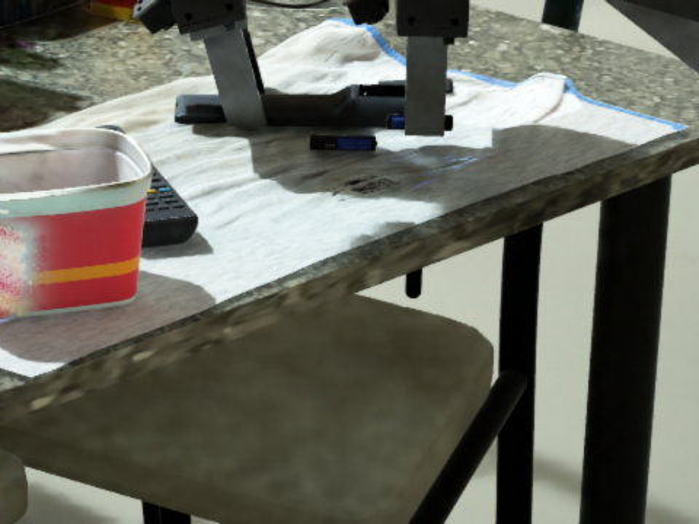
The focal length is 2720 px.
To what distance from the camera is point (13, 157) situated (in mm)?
1561

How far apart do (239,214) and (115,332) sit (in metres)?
0.19

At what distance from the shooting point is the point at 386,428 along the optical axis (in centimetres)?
208.4

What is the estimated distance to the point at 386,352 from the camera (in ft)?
7.26

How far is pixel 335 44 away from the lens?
1.95m

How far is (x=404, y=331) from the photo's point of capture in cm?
225.5

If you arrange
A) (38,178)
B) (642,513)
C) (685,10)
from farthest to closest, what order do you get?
(642,513) → (38,178) → (685,10)

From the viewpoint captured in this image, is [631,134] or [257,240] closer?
[257,240]

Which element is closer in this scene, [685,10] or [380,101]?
[685,10]

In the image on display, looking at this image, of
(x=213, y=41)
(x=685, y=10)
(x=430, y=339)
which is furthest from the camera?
(x=430, y=339)

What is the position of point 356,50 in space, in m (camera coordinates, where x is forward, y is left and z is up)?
(1.948, -0.005, 0.152)

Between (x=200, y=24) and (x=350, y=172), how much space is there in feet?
0.44

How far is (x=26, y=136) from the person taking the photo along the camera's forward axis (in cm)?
156.1

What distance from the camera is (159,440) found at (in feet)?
6.74

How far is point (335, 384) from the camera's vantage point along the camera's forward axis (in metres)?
2.15

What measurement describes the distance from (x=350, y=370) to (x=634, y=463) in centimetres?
27.2

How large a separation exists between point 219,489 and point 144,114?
0.33 meters

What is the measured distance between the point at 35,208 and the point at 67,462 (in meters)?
0.63

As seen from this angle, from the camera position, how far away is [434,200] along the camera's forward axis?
1694 mm

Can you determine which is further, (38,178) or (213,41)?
(213,41)

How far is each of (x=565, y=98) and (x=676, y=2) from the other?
476mm

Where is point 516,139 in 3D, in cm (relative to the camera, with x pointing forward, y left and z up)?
(179.6, -11.0, 8.1)

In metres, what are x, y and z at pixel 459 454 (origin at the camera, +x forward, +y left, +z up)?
(2.152, -0.087, -0.153)
